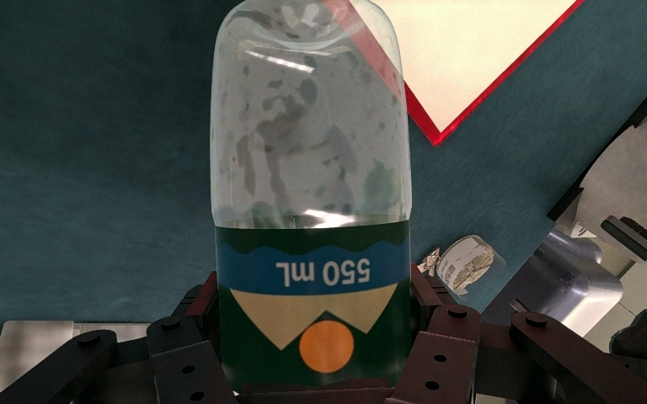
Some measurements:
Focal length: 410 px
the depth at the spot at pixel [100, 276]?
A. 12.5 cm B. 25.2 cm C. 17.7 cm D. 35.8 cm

B

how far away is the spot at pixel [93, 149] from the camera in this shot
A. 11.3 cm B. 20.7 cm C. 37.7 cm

B

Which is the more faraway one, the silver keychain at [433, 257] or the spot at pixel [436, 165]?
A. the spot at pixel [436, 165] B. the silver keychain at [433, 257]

B

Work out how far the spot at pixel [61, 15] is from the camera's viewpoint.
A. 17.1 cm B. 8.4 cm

A

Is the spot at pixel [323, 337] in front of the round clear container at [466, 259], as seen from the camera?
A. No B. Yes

B

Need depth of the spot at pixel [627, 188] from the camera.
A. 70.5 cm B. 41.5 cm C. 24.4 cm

B

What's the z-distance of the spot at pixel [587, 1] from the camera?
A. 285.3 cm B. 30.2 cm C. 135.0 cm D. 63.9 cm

B

